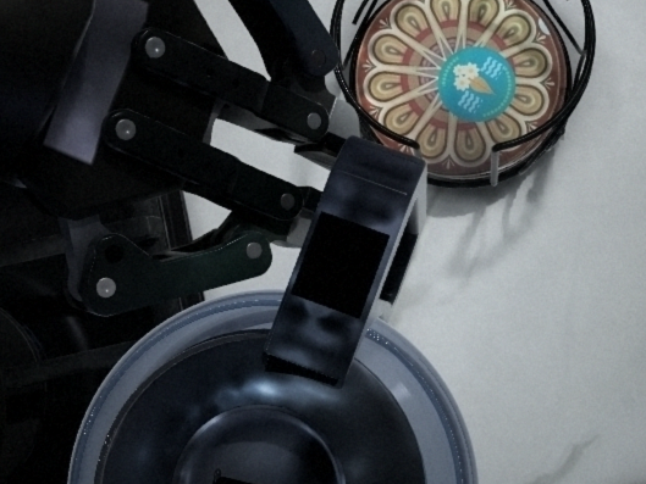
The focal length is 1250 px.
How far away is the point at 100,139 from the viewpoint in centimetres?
36.0

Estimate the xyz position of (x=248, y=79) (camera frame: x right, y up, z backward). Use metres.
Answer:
(-0.022, 0.049, -0.375)

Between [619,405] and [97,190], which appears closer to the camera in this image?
[97,190]

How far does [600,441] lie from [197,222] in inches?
9.11

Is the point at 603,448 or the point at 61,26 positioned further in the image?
the point at 603,448

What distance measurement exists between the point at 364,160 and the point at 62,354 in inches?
13.45

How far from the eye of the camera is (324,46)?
390 mm

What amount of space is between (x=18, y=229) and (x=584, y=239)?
0.988ft

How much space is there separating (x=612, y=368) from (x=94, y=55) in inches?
14.06

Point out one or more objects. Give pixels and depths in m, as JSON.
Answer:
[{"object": "round black wire coaster holder", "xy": [568, 101], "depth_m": 0.559}]

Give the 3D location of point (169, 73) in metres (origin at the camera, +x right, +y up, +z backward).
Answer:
(-0.045, 0.049, -0.364)

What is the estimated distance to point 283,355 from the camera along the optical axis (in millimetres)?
356

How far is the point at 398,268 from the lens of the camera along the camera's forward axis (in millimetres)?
436

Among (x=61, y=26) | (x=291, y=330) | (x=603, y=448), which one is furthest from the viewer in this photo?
(x=603, y=448)

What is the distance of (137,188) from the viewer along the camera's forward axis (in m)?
0.37

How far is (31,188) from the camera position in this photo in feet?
1.17

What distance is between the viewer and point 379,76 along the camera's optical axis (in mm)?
621

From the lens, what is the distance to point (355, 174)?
0.36m
